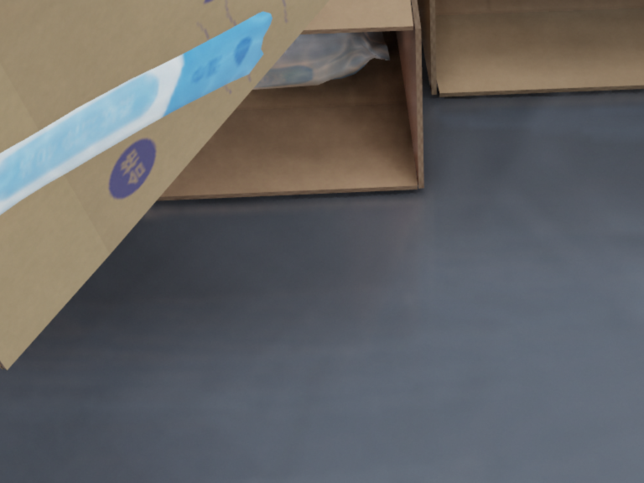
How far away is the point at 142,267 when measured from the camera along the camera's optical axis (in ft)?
2.490

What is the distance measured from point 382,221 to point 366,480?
0.112m

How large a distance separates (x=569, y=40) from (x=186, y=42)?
0.289 meters

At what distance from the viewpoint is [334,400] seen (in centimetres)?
72.5

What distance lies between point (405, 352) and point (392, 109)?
0.370ft

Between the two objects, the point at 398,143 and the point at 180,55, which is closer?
the point at 180,55

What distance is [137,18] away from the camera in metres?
0.555

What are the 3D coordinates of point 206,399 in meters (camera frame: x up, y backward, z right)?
(-0.053, -0.723, -0.039)

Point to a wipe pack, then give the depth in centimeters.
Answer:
(212, 69), 59.6 centimeters

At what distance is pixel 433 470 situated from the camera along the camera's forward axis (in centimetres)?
70.8

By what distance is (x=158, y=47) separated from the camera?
0.570 meters

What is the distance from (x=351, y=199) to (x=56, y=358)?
126 mm

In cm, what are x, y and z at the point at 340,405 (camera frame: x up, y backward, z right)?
(-5.5, -72.4, 0.6)

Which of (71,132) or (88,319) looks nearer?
(71,132)

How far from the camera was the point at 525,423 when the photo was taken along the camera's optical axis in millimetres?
721

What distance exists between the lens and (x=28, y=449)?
2.323ft

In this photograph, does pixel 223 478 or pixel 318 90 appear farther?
pixel 318 90

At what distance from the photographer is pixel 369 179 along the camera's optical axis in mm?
783
